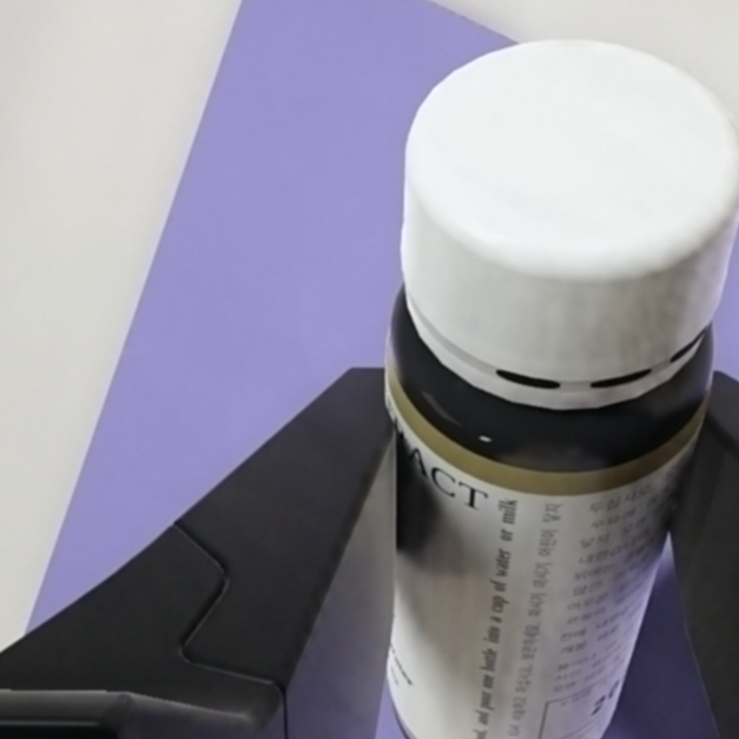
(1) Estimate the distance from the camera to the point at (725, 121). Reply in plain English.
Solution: The point at (725, 121) sits about 0.080 metres away.
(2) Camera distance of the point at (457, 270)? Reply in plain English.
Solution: Maybe 0.077 metres.
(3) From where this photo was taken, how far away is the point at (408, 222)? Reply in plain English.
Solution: Estimated at 0.082 metres.
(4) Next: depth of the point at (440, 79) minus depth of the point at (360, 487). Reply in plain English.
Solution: The point at (440, 79) is farther by 0.096 metres.
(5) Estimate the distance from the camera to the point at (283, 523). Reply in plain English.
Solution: Roughly 0.078 metres from the viewpoint.
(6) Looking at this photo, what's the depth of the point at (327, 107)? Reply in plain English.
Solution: 0.194 metres or so.
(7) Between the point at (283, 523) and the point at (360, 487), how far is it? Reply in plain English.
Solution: The distance is about 0.007 metres.
